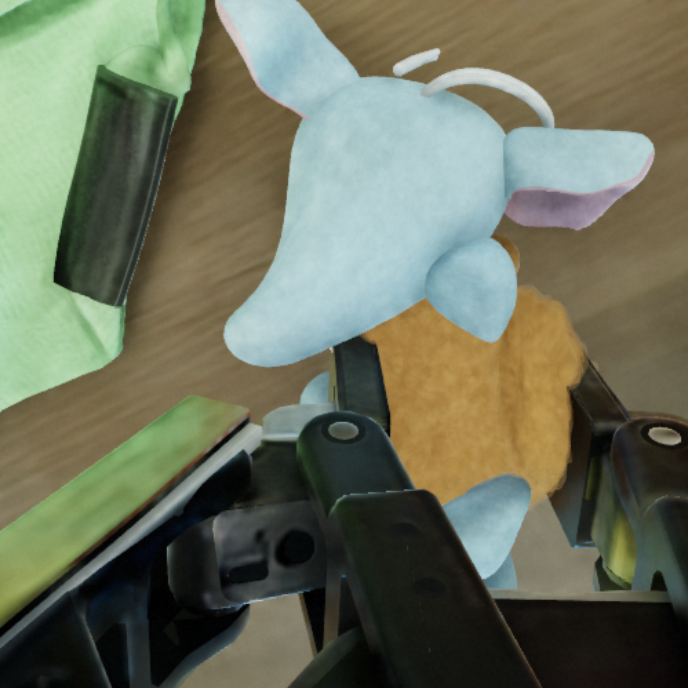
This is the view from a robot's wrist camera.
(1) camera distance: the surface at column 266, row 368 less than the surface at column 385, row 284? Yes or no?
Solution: no
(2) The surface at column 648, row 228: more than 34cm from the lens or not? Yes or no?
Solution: no
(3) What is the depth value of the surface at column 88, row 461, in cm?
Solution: 22.9cm
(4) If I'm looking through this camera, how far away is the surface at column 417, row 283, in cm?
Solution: 14.3cm
